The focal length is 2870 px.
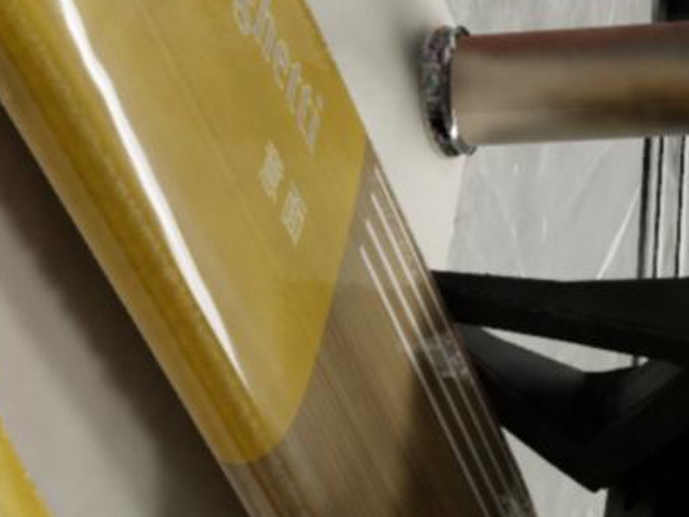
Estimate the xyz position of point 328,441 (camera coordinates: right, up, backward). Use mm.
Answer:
(-3, -31, -479)

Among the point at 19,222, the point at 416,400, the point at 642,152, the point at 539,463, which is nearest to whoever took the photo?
the point at 19,222

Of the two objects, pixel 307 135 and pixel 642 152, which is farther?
pixel 642 152

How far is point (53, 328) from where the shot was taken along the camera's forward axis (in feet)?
1.427

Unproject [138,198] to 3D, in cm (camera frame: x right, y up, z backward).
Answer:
(-3.0, 0.9, -41.8)

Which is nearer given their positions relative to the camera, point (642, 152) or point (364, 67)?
point (364, 67)

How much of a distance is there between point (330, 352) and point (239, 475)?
0.027 metres

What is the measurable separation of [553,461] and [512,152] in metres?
0.309

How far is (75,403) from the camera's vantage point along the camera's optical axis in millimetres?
441

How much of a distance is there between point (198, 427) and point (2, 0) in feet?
0.332

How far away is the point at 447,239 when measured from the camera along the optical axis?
613 mm

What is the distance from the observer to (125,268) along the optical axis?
426 mm

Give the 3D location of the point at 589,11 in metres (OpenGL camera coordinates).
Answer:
(0.083, 0.084, -0.976)

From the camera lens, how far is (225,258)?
0.441 metres

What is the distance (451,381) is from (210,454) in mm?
67

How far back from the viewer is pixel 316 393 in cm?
47.4

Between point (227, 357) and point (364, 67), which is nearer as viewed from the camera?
point (227, 357)

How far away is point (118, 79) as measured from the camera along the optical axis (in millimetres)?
407

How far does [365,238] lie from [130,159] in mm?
91

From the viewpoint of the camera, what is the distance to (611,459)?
584mm

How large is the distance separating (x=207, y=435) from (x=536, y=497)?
44.3 cm

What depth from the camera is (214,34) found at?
0.437m

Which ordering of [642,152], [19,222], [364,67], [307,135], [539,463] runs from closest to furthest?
1. [19,222]
2. [307,135]
3. [364,67]
4. [539,463]
5. [642,152]
